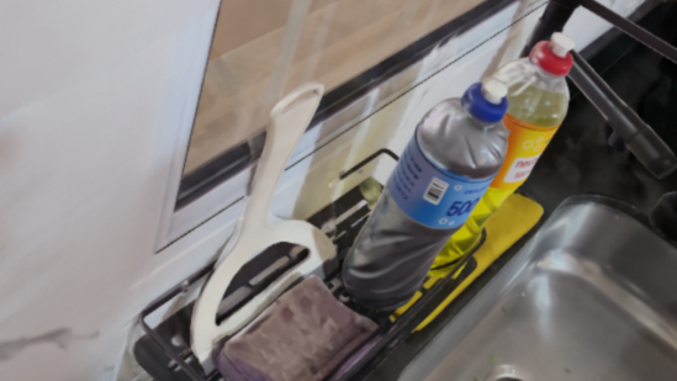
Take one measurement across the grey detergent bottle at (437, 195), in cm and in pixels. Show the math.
True size ~ 6.4 cm
Endpoints: (392, 170), (470, 214)
Size in pixels = sqrt((470 - 392)**2 + (214 - 170)**2) = 90 px
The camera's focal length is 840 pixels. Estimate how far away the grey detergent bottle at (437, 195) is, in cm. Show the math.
Depth = focal length * true size / size in pixels = 840 * 6.4 / 90 = 59.7 cm
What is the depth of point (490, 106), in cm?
54.5
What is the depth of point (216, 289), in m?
0.615
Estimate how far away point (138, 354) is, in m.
0.605
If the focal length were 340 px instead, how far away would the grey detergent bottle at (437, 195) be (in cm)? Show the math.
Depth = focal length * true size / size in pixels = 340 * 6.4 / 90 = 24.2 cm
